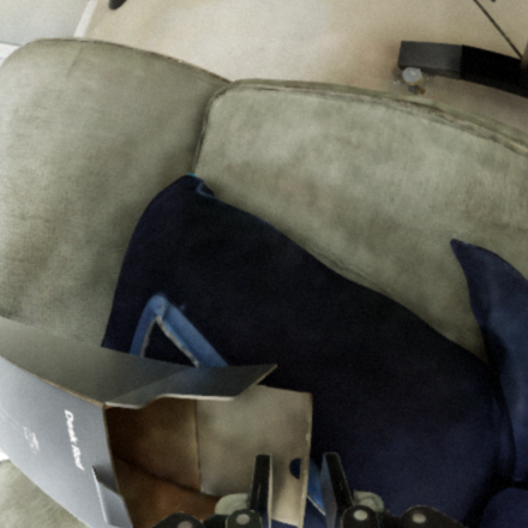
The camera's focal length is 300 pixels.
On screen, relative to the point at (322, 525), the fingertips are higher.
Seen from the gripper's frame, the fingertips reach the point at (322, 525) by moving 1.8 cm to the right, 6.1 cm down and 1.5 cm forward.
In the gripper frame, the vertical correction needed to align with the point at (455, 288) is 7.3 cm up.
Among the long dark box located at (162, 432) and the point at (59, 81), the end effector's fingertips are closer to the long dark box located at (162, 432).
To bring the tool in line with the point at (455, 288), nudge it right.
